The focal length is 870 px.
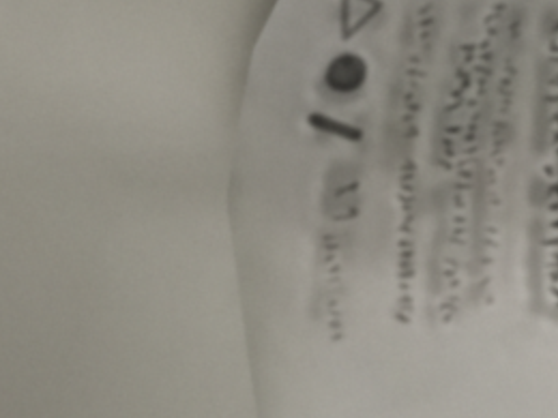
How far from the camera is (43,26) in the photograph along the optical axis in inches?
5.87

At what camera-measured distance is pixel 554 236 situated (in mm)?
147

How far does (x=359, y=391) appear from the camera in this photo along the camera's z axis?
157mm

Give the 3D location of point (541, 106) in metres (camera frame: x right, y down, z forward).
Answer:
(0.044, -0.017, 0.144)

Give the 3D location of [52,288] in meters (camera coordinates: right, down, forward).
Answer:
(-0.040, 0.014, 0.157)

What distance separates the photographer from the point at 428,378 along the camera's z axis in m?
0.156

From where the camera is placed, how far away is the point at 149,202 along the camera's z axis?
0.153 meters

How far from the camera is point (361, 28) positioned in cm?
14.2

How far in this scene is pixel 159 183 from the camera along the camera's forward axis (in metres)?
0.153

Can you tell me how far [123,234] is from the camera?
15.5cm

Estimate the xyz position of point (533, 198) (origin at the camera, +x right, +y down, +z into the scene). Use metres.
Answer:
(0.044, -0.002, 0.147)

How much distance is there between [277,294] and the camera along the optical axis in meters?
0.155
